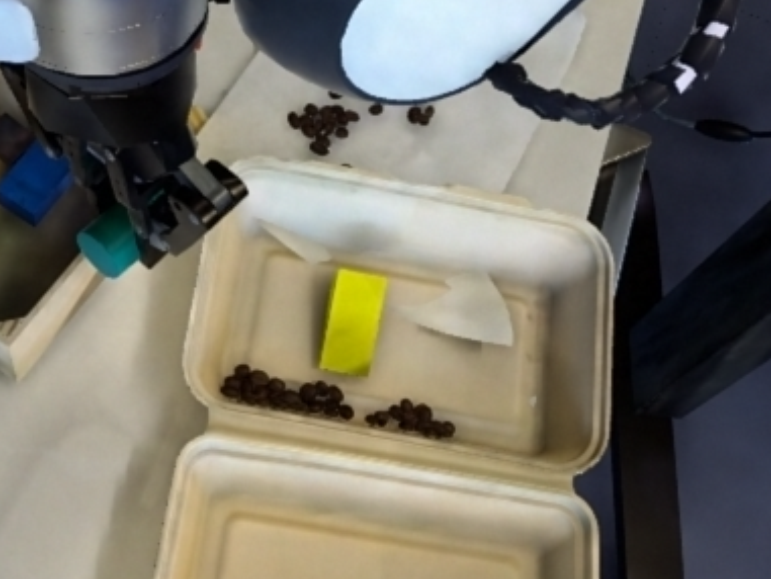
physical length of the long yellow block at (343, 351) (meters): 0.059
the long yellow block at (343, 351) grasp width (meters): 0.031
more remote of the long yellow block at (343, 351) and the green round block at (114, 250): long yellow block
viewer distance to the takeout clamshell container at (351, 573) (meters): 0.646
